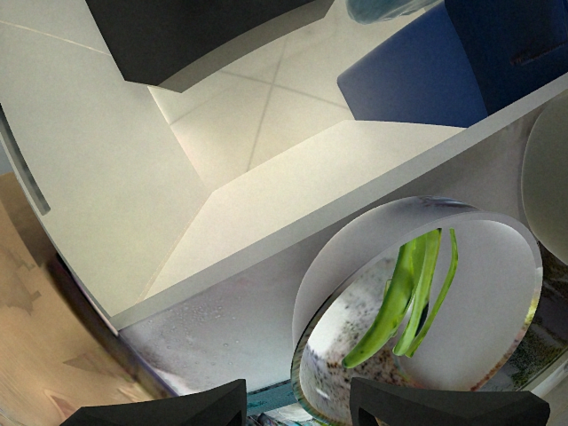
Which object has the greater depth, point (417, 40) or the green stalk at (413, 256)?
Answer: point (417, 40)
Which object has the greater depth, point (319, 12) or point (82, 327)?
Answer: point (319, 12)
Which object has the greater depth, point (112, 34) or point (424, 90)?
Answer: point (112, 34)
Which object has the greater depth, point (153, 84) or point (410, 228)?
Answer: point (153, 84)
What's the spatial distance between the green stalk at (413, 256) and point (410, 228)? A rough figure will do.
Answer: 4 cm or so.
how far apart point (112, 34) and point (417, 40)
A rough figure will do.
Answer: The distance is about 66 cm.
